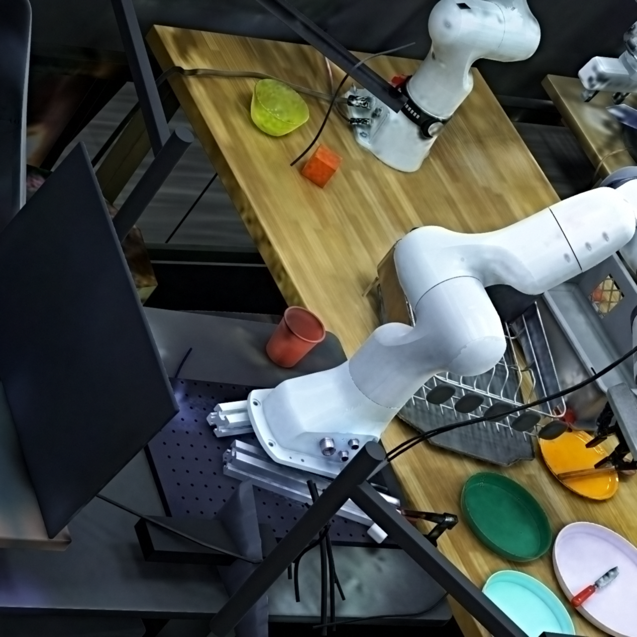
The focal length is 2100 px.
What's the distance to the red cup at <293, 334> from the camera position? In meters, please.
Answer: About 3.46 m
Between the knife at <581, 596> and the spot at pixel <350, 307>, how far is it? In meters, please.
Answer: About 0.68 m
Report the point-to-point distance between the spot at pixel <320, 145> and the red cup at <293, 334>. In meters, please.
Answer: About 0.68 m
what depth is the green plate at <511, 529> at
In meters, please.
Answer: About 3.64 m
Quick check: how far is the green plate at <511, 529> from the spot at pixel <216, 461>? In meters, please.
Answer: About 0.64 m
If you measured straight from the spot at pixel <620, 249> to the yellow green bowl at <267, 112> with a ruler, what would you get? In meters, please.
Answer: About 1.03 m
Looking at this photo, what's the depth of the knife at <581, 596>? In meters, please.
Answer: About 3.57 m
